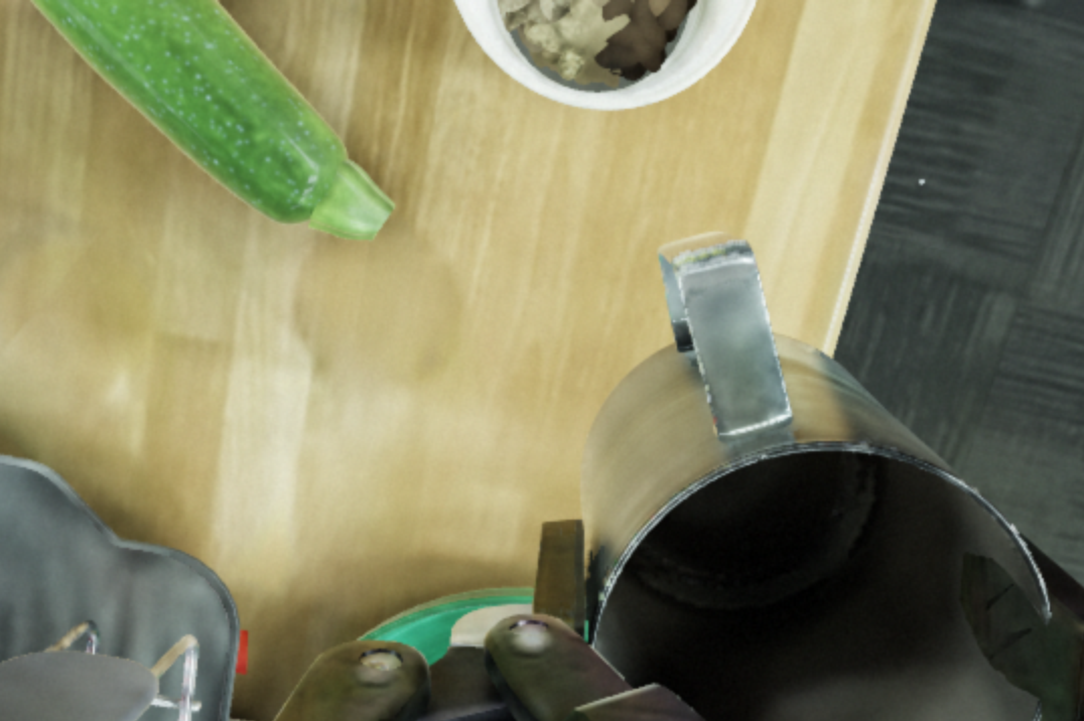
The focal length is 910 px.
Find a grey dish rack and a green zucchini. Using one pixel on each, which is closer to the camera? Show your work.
Grey dish rack: pixel (85, 693), depth ≈ 23.1 cm
Green zucchini: pixel (218, 111), depth ≈ 25.7 cm
Compare the depths: 23.1 < 25.7
Closer to the camera: grey dish rack
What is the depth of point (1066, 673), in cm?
12.7
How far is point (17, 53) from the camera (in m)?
0.29
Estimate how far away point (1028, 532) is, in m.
1.16
